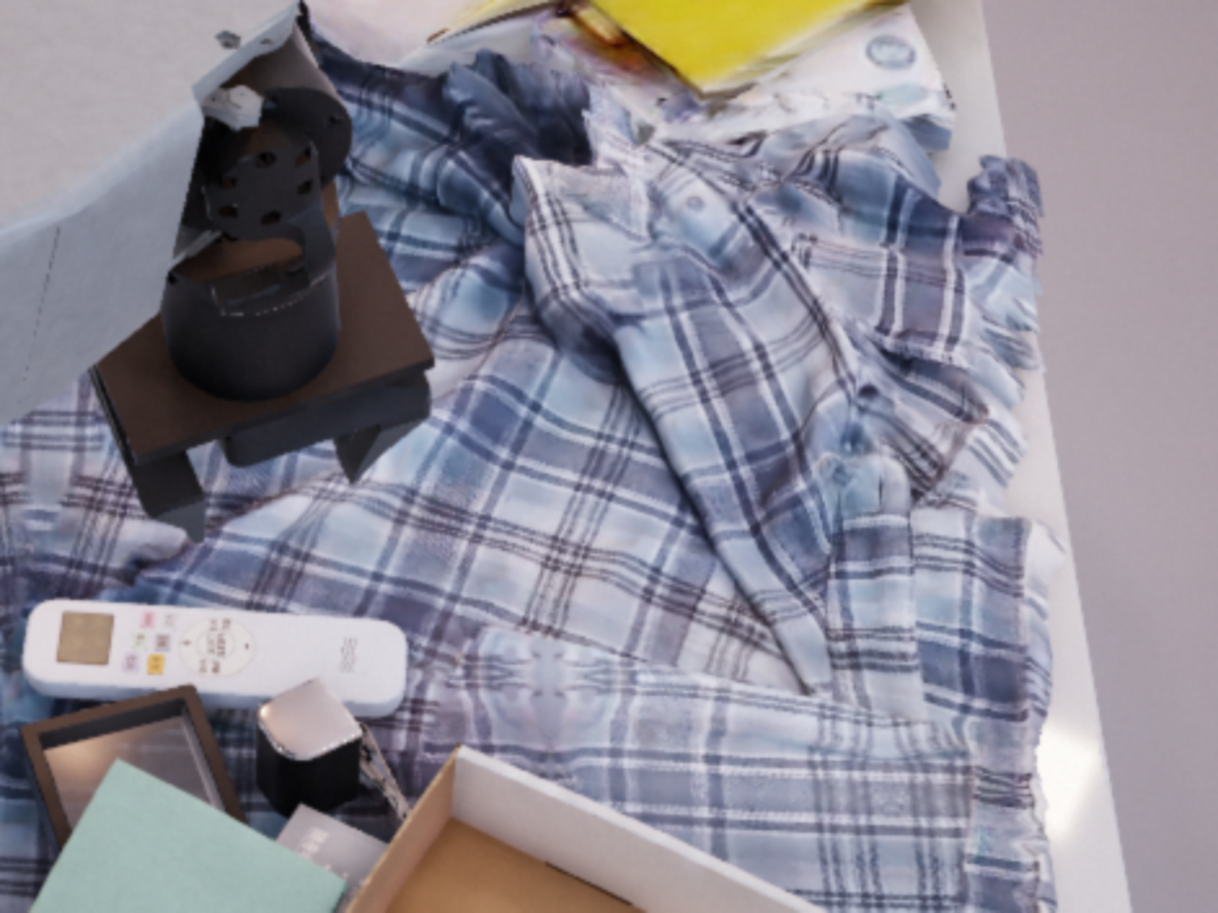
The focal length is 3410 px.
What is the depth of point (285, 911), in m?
1.24
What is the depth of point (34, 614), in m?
1.34
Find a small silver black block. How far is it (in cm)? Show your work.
Position in the image: (306, 720)
Edges: (256, 747), (362, 747)
Apparent span = 362 - 256 = 106 px
True span ≈ 4.0 cm
Depth = focal length * true span / apparent span = 3410 * 4.0 / 106 = 128.7 cm
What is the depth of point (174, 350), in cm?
109.2
